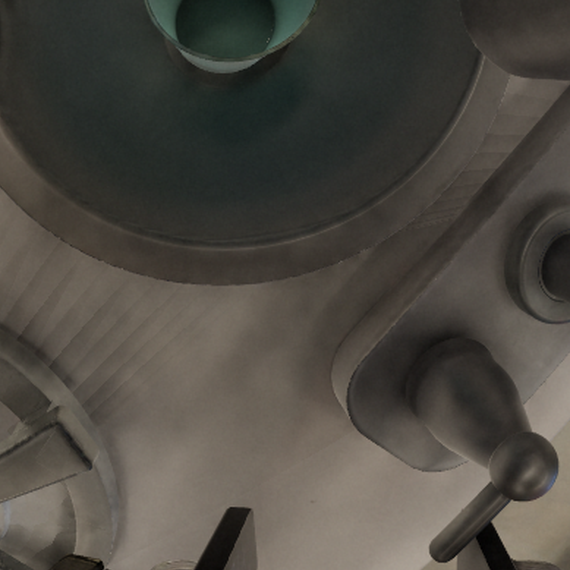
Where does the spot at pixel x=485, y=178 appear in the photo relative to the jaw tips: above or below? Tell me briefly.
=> In the photo, the spot at pixel x=485, y=178 is above the jaw tips.
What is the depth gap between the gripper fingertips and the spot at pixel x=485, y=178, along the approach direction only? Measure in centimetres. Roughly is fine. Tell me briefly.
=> Close to 2 centimeters.
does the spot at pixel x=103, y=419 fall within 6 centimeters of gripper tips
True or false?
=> False.
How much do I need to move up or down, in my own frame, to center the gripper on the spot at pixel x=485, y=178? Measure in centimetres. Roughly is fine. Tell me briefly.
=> Target offset 10 centimeters up.
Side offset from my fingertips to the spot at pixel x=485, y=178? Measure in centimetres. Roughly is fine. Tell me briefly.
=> Just about 4 centimeters right.
